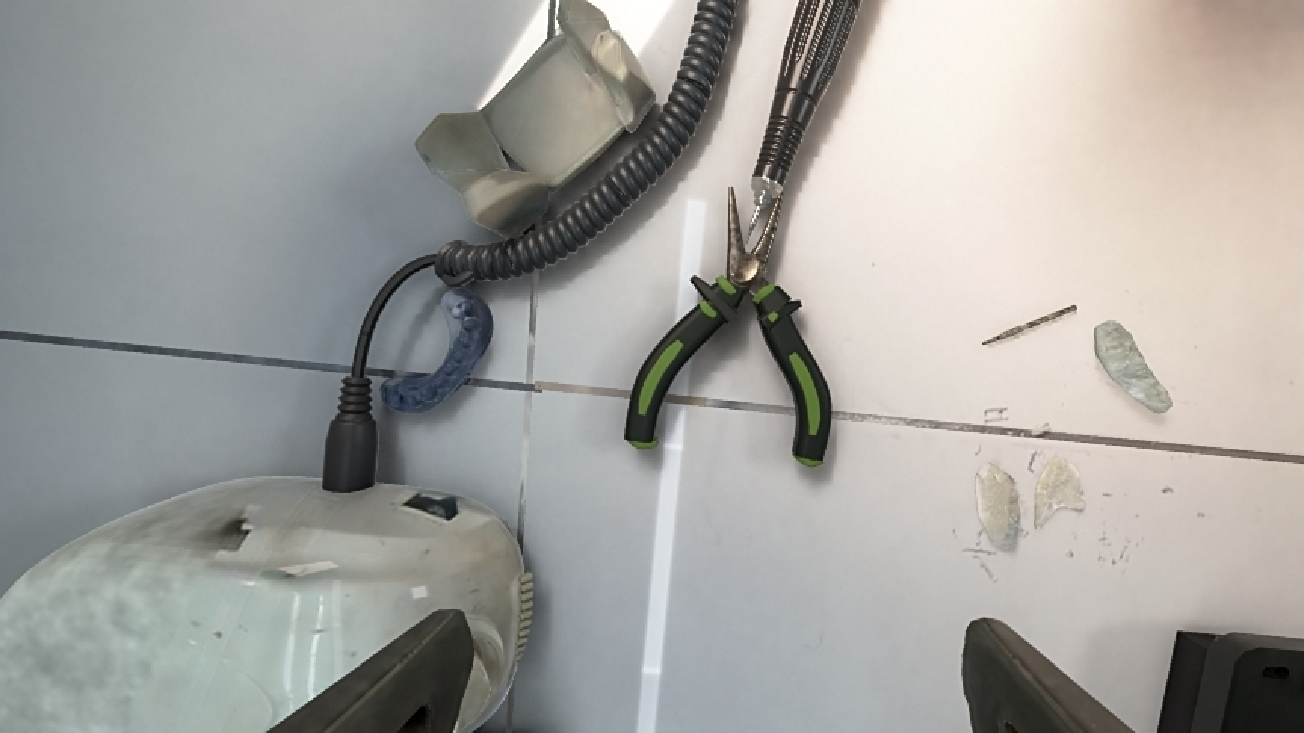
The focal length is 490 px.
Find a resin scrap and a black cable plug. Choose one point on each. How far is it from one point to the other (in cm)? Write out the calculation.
Resin scrap: pixel (1058, 473), depth ≈ 21.1 cm
Black cable plug: pixel (351, 457), depth ≈ 18.6 cm
Gap across the image ≈ 28.6 cm
Depth gap = 21.1 - 18.6 = 2.5 cm
Total distance = sqrt(gap across the image^2 + depth gap^2) = sqrt(28.6^2 + 2.5^2) = 28.7 cm
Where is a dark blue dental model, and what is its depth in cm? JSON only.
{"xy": [478, 322], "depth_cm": 19.6}
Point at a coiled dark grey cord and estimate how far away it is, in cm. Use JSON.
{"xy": [713, 12], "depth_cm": 18.3}
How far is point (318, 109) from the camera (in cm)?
19.8
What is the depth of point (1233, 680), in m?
0.194
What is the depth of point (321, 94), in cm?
19.8
